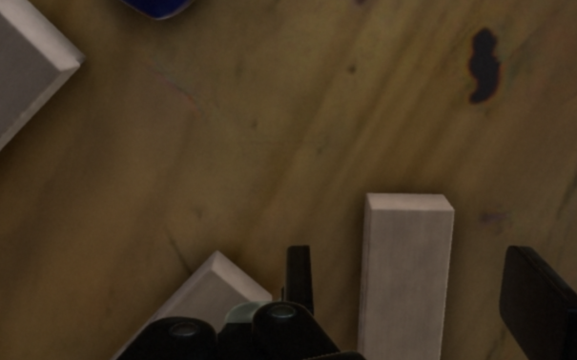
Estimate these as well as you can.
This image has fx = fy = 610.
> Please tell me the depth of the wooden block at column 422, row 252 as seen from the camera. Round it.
0.18 m
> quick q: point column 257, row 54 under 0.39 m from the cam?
yes
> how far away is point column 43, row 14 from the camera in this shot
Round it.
0.18 m
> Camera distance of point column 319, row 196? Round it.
0.20 m
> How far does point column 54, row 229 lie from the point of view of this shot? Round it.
0.20 m
